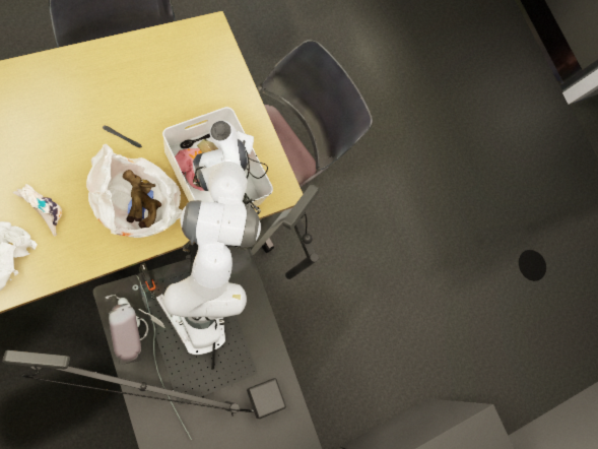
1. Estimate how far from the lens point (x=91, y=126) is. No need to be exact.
2.1 metres, roughly.
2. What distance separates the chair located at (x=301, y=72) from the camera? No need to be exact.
Close to 2.4 metres.
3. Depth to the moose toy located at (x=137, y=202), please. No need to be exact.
About 2.0 metres.
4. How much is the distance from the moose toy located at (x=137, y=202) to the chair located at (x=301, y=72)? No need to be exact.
Somewhere around 0.9 metres.
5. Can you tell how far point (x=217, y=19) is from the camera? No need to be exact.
Estimated at 2.4 metres.
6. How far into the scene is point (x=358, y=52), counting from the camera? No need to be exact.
Point (x=358, y=52) sits about 3.8 metres away.
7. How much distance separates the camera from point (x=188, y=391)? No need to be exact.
Roughly 2.0 metres.
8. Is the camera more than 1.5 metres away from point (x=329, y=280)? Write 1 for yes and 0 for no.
1
